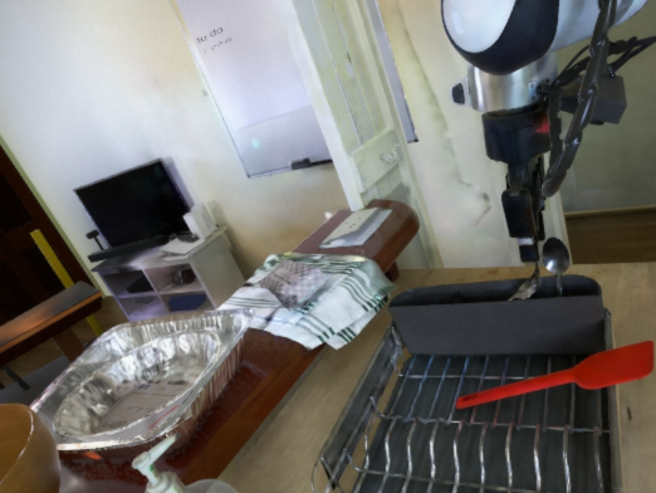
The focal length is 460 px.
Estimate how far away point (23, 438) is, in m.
0.57
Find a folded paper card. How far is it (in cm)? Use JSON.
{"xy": [366, 220], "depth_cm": 109.8}
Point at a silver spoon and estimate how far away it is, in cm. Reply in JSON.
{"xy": [557, 264], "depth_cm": 64.7}
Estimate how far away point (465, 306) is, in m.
0.67
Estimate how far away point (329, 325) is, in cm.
75.0
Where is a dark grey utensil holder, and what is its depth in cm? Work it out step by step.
Pixel: (432, 316)
Edge pixels: (390, 315), (604, 315)
Span in pixels = 604 − 390 = 214 px
Actual span ≈ 30.0 cm
Depth = focal length × actual span / span in pixels = 460 × 30.0 / 214 = 64.5 cm
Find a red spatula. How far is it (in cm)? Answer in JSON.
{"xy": [601, 376], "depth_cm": 51.3}
